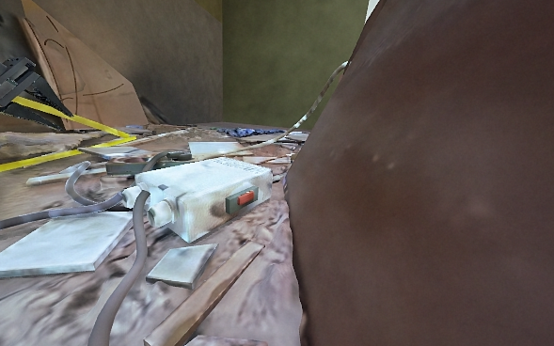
From the viewpoint of this photo, the narrow brown strip at <162, 341> is 11.4 centimetres away.
Comparing the surface at <497, 154> and the white switch box at <222, 194>, the smaller distance from the camera belongs to the surface at <497, 154>.
The surface at <441, 319> is at a depth of 6.8 centimetres.
